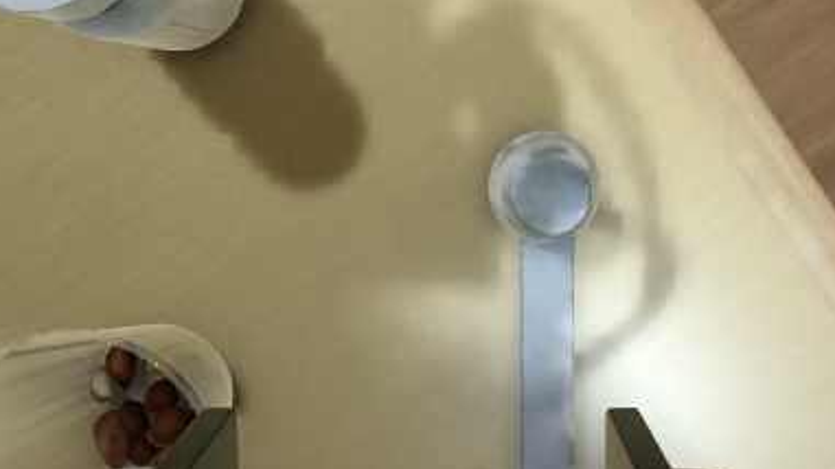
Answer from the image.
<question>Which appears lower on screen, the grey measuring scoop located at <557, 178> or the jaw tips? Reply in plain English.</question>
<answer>The jaw tips are lower in the image.</answer>
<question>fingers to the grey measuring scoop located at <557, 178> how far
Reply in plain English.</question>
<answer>The distance from the fingertips to the grey measuring scoop located at <557, 178> is 9.8 cm.</answer>
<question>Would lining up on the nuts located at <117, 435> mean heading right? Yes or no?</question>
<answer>No.</answer>
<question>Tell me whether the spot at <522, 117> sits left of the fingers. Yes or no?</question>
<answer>No.</answer>
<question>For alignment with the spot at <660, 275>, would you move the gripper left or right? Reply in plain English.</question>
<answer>To reach the spot at <660, 275>, the hand has to go right.</answer>
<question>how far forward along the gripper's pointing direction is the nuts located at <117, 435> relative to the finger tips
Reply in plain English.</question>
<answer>In the gripper's forward direction, the gap from the tips to the nuts located at <117, 435> measures 9.4 cm.</answer>
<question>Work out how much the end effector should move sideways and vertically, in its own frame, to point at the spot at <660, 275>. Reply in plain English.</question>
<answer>The in-plane displacement from the gripper axis to the spot at <660, 275> amounts to 8.4 cm right and 1.7 cm up.</answer>
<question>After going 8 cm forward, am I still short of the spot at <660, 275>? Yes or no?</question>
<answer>Yes.</answer>
